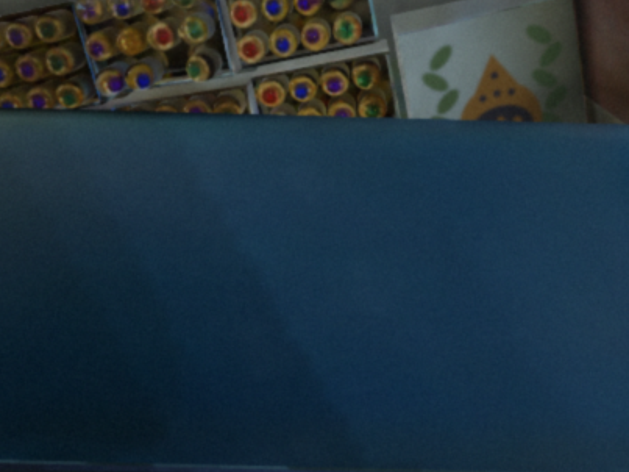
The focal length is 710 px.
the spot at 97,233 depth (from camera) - 0.05 m
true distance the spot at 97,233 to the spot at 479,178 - 0.03 m
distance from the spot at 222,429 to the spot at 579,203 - 0.03 m
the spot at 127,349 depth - 0.04 m
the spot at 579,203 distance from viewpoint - 0.05 m
